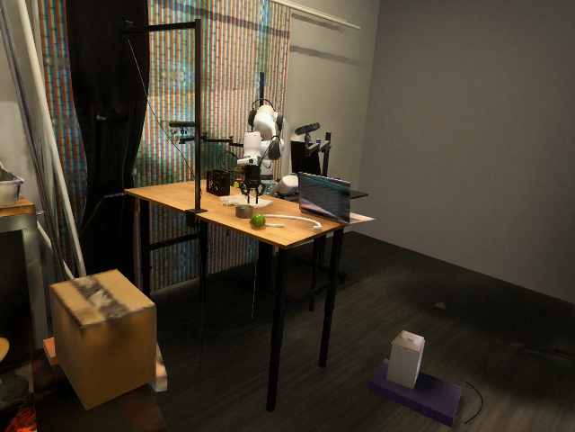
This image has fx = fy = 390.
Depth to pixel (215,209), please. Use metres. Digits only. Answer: 1.98
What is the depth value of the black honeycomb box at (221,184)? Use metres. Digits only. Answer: 2.23
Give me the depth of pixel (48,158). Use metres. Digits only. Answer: 2.16
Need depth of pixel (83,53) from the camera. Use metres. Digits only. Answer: 2.06
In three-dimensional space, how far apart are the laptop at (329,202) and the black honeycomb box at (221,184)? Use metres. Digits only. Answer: 0.69
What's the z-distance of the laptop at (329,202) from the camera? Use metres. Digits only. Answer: 1.88
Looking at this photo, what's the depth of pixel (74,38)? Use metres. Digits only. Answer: 2.02
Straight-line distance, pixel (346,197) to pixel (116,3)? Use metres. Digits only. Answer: 1.64
